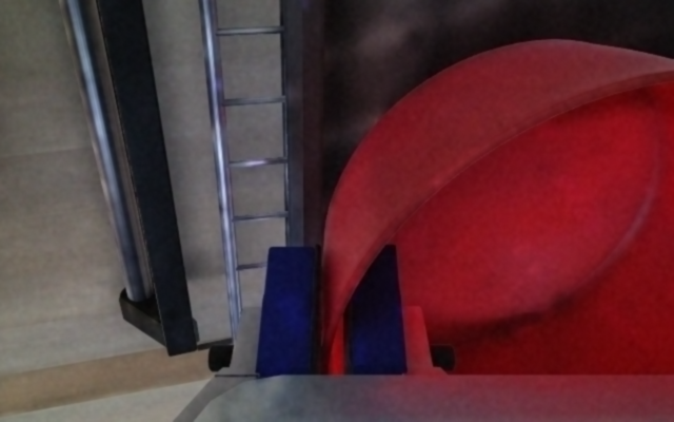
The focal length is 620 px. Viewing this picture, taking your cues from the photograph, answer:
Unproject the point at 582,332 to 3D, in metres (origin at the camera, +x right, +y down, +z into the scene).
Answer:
(0.074, 0.037, 0.188)

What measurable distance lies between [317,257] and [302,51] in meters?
0.04

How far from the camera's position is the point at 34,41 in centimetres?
25.2

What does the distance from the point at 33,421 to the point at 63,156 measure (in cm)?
18.5

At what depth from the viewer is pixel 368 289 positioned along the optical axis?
12.4cm

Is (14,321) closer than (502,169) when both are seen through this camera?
No

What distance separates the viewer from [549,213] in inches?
6.76

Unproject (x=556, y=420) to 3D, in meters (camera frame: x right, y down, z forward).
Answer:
(0.020, 0.019, 0.057)

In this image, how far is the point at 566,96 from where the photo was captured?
0.324ft

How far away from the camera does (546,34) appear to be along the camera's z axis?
0.513ft

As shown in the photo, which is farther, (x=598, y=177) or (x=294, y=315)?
(x=598, y=177)

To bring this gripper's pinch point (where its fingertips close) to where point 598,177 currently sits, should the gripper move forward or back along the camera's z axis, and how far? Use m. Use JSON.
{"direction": "forward", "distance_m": 0.024}

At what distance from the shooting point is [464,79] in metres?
0.12

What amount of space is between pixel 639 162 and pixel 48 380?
0.33 meters

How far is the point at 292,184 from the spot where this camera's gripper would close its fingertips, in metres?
0.03

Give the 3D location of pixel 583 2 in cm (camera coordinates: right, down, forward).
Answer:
(6.1, -5.1, 15.4)

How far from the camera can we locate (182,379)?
0.38 meters

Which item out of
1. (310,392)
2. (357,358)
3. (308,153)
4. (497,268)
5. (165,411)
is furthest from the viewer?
(165,411)

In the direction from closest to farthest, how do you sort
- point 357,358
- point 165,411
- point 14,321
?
point 357,358
point 14,321
point 165,411

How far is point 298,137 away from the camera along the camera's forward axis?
0.15 m

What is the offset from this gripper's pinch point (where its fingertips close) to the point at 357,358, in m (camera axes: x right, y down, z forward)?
(0.005, 0.011, -0.034)

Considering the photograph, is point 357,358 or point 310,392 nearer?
point 310,392

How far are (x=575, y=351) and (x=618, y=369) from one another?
0.01 m

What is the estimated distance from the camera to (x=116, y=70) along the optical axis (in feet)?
0.72

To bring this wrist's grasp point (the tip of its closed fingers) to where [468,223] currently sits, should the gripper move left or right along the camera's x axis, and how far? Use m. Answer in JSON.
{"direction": "right", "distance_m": 0.036}

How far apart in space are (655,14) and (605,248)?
0.07 meters

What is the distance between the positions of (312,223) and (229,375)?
0.06 metres
